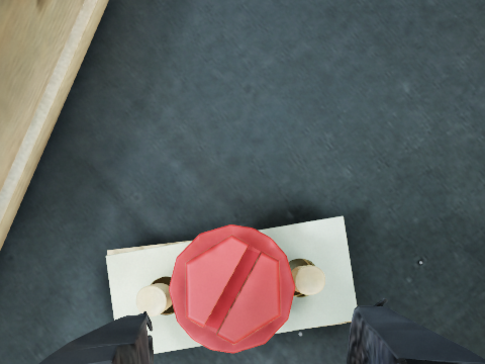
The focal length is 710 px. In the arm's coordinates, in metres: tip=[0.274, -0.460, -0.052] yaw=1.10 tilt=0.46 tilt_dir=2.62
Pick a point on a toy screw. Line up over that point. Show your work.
Toy screw: pixel (244, 286)
Spot straight below the gripper: (243, 315)
Gap right in the picture ~ 0.000 m
Gap up in the picture ~ 0.007 m
Picture right, in the arm's axes = (cos(yaw), sin(yaw)) = (cos(1.10), sin(1.10)) = (0.454, 0.891)
Picture up, in the arm's axes = (-sin(yaw), cos(yaw)) = (-0.891, 0.454)
Move = gap right * picture right + gap up * picture up = 0.000 * (0.454, 0.891) + 0.007 * (-0.891, 0.454) = (-0.006, 0.003) m
New position = tip + move = (0.274, -0.460) + (-0.006, 0.003) = (0.268, -0.457) m
Length of the move = sqrt((-0.006)**2 + 0.003**2) = 0.007 m
Lined up before moving (within 0.02 m)? 0.007 < 0.02, so yes
